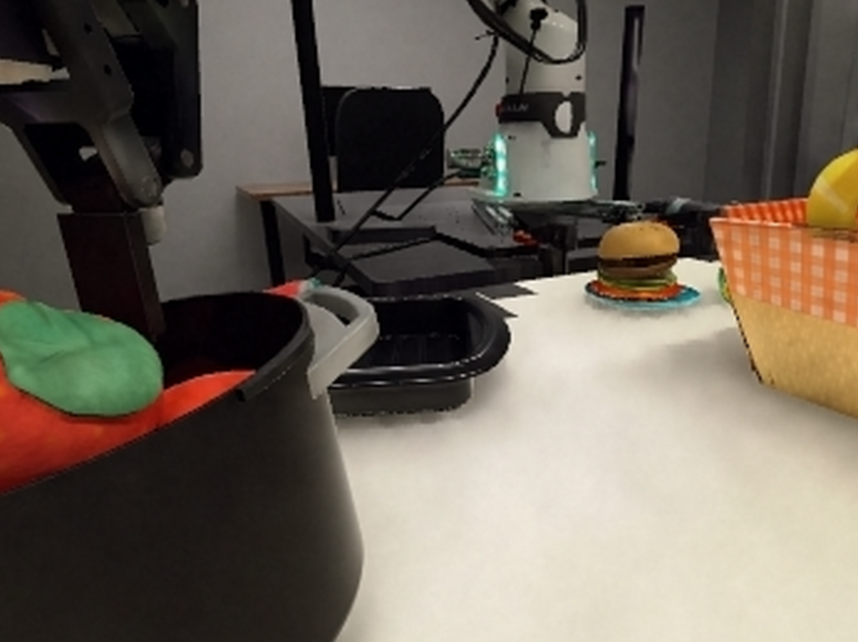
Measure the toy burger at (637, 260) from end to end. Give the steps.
Actual size ≈ 6.5 cm
Edge pixels: (637, 223), (637, 301)
Size in the image = 301 - 223 = 78 px
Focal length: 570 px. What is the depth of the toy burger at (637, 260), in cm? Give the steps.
Distance from the camera = focal length × actual size / size in the image = 570 × 6.5 / 78 = 47.5 cm
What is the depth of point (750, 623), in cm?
16.8
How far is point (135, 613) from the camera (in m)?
0.10
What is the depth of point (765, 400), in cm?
30.9
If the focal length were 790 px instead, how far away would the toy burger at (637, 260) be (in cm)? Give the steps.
Distance from the camera = focal length × actual size / size in the image = 790 × 6.5 / 78 = 65.8 cm
